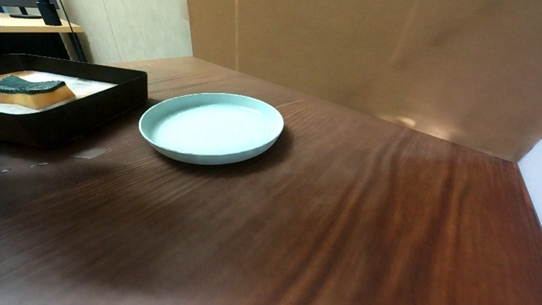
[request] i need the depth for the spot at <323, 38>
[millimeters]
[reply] approximately 399 millimeters
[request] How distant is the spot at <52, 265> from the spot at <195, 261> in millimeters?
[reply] approximately 89 millimeters
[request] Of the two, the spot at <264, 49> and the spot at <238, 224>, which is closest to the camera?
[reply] the spot at <238, 224>
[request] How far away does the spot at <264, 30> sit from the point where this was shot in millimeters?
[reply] approximately 474 millimeters
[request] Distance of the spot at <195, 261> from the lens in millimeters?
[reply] approximately 144 millimeters
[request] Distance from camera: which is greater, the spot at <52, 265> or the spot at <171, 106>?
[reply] the spot at <171, 106>
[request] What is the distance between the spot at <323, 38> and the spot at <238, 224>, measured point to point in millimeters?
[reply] approximately 382 millimeters
